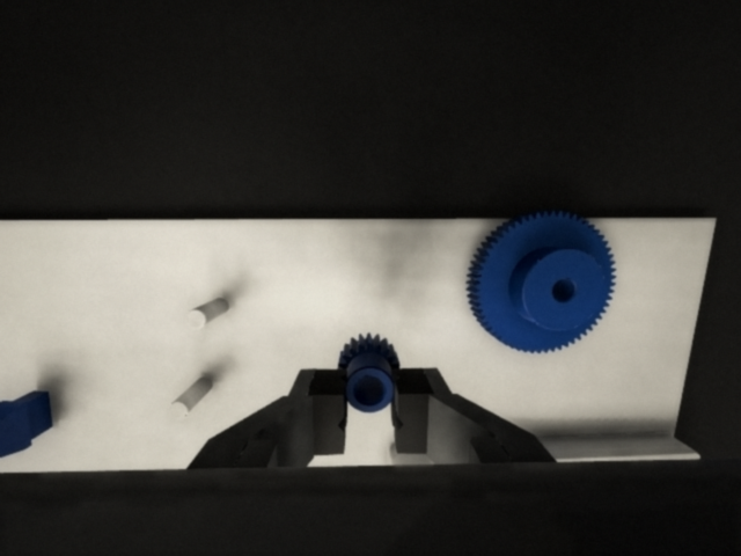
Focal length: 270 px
[request] Fingertips: closer than 10 cm to the large blue toothed disc at pixel (522, 290)? Write 1 for yes and 0 for no.
[reply] 1
